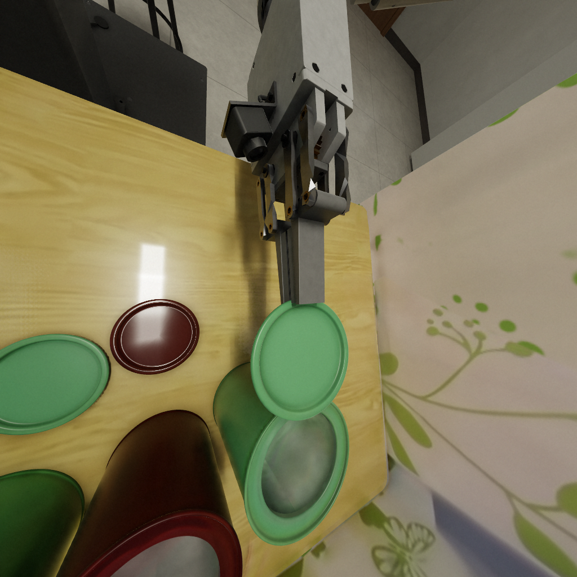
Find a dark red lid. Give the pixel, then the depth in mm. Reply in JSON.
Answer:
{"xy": [145, 349], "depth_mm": 217}

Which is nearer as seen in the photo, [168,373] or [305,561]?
[168,373]

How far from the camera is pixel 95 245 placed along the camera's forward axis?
0.682 ft

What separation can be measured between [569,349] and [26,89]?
2.115 feet

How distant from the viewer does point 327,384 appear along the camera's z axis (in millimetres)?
151

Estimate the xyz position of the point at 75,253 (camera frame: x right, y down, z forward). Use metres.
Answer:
(-0.227, -0.038, 0.199)

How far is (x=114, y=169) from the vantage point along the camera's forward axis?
22.4 cm

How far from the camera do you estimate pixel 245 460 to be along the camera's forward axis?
14.0 centimetres

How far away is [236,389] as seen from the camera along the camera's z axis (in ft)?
0.702

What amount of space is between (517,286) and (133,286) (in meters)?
0.485

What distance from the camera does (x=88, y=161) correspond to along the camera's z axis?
21.3 cm

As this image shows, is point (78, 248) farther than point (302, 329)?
Yes

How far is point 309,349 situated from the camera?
0.146 m

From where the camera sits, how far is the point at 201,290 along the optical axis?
0.257 meters

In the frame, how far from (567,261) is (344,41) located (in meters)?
0.323

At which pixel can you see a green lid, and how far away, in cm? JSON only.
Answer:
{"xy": [303, 384], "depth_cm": 14.0}

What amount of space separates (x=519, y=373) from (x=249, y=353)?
1.145ft

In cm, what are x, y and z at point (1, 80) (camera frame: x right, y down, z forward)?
(-28.7, -20.9, 18.7)

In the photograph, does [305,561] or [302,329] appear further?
[305,561]
